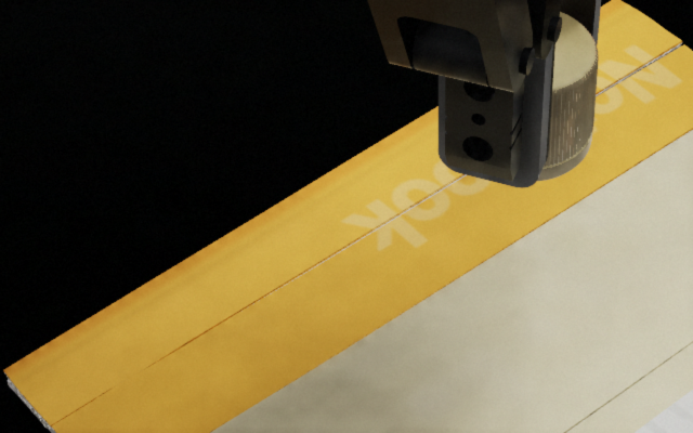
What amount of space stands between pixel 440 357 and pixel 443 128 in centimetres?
7.5

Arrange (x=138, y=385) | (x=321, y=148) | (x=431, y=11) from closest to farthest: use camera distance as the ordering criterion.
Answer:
(x=431, y=11), (x=138, y=385), (x=321, y=148)

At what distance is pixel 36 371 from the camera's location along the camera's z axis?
1.372ft

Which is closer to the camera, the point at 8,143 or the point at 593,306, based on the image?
the point at 593,306

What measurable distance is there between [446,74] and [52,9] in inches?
9.59

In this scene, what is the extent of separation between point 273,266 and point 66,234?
0.061 meters

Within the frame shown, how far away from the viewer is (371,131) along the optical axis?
1.598ft

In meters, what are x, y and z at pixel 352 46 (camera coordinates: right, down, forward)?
(0.002, -0.050, 0.514)

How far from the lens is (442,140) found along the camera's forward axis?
14.30 inches

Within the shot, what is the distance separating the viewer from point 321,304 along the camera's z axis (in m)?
0.428

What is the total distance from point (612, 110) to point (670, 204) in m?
0.038

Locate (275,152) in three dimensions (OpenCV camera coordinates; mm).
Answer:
(-20, -18, 482)

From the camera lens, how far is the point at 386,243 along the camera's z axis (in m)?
0.442

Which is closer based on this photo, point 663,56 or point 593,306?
point 593,306

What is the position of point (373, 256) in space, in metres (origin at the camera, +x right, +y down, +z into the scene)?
(0.007, 0.010, 0.439)

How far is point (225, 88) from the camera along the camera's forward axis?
1.648 feet

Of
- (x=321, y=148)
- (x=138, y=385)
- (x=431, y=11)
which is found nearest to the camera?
(x=431, y=11)

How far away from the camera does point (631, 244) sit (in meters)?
0.440

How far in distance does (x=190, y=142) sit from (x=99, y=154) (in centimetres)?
2.5

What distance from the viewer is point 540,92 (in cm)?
34.4

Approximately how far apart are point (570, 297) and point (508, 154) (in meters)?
0.088

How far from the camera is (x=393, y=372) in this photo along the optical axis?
0.412 metres

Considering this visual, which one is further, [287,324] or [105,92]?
[105,92]
